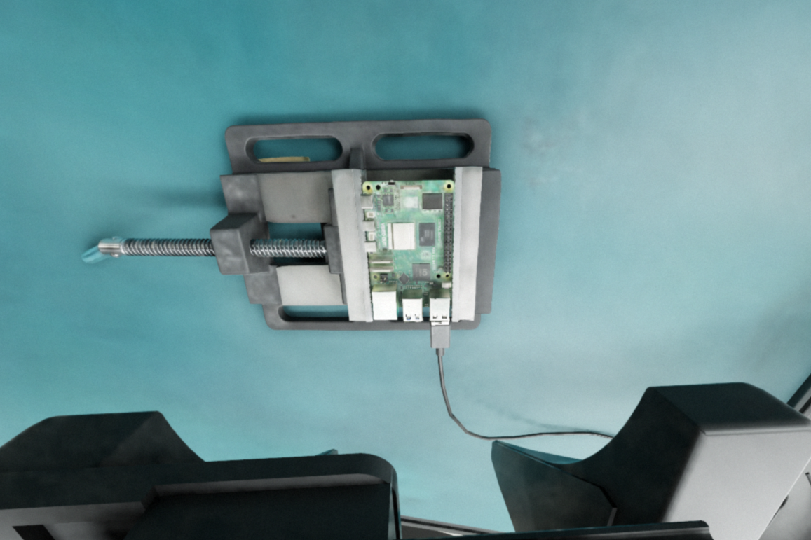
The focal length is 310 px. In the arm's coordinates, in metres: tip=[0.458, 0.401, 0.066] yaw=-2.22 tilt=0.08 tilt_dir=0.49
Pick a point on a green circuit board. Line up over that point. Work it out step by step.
Green circuit board: pixel (426, 239)
Going straight down, the gripper lands at: (422, 328)
Error right in the picture ≈ 0.007 m
Error up in the picture ≈ 0.088 m
Picture right, in the arm's axes = (cos(yaw), sin(yaw)) = (cos(-2.22), sin(-2.22)) = (-0.605, -0.797)
Picture up, in the arm's axes = (-sin(yaw), cos(yaw)) = (0.797, -0.605)
Move = error right × picture right + error up × picture up = 0.007 × (-0.605, -0.797) + 0.088 × (0.797, -0.605) = (0.066, -0.059) m
New position = tip + move = (0.458, 0.401) + (0.066, -0.059) = (0.524, 0.342) m
Length of the move = √(0.066² + (-0.059)²) = 0.089 m
Lined up before moving (within 0.02 m)? 0.089 ≥ 0.02, so no
